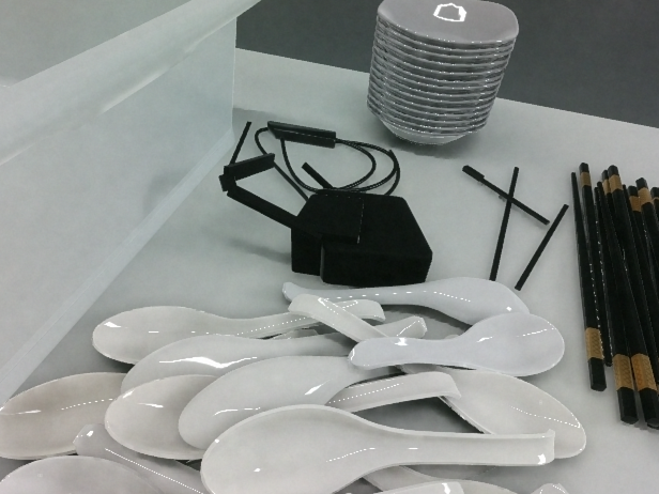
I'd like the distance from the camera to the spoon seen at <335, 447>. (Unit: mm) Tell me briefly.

From the viewpoint of this photo, the spoon seen at <335, 447> is 180 mm away.

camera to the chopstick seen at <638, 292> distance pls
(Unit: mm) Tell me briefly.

The distance from the camera to the chopstick seen at <638, 292> is 283 mm.

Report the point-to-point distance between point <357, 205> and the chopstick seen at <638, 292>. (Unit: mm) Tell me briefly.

The distance of point <357, 205> from the chopstick seen at <638, 292> is about 201 mm.

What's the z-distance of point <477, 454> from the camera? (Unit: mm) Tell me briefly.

The camera sees point <477, 454> at a depth of 186 mm.

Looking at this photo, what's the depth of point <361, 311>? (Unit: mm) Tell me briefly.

The distance between the lens and point <361, 311> is 252 mm.

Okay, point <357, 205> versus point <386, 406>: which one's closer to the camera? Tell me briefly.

Weighing point <357, 205> against point <386, 406> for camera distance, the nearer is point <386, 406>.

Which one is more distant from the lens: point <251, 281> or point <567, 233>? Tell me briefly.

Ranking point <251, 281> and point <567, 233> by depth, the farther comes out as point <567, 233>.

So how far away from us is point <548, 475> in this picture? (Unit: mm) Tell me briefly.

Point <548, 475> appears at a camera distance of 208 mm.

